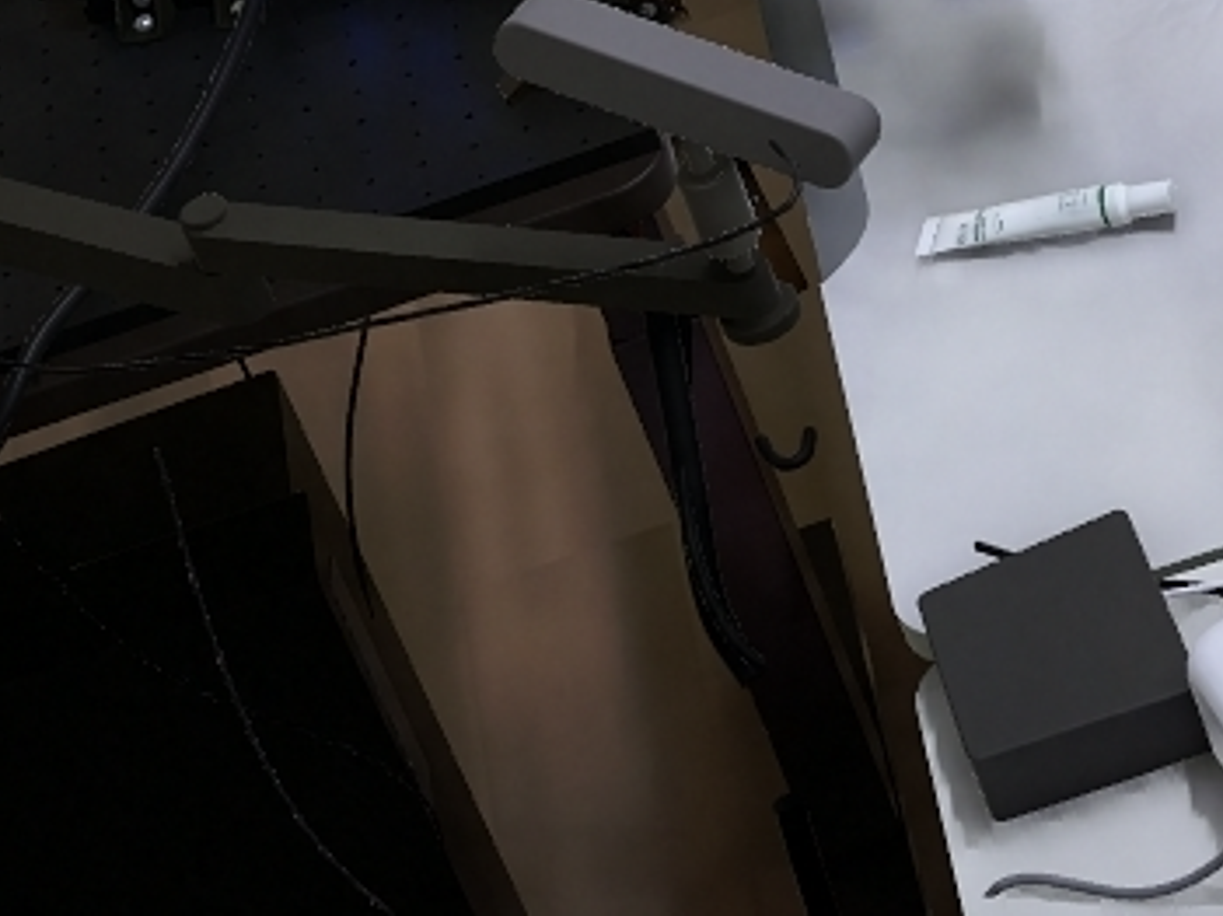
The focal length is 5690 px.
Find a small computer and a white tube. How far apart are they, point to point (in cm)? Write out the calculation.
Small computer: pixel (1043, 655), depth: about 267.8 cm
White tube: pixel (1039, 225), depth: about 299.2 cm
Difference in the image plane: about 19.5 cm
Depth difference = 299.2 - 267.8 = 31.4 cm
Distance = sqrt(difference in the image plane^2 + depth difference^2) = sqrt(19.5^2 + 31.4^2) = 37.0 cm
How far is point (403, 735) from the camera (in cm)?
342.2
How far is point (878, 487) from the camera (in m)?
2.883
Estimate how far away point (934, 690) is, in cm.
274.7
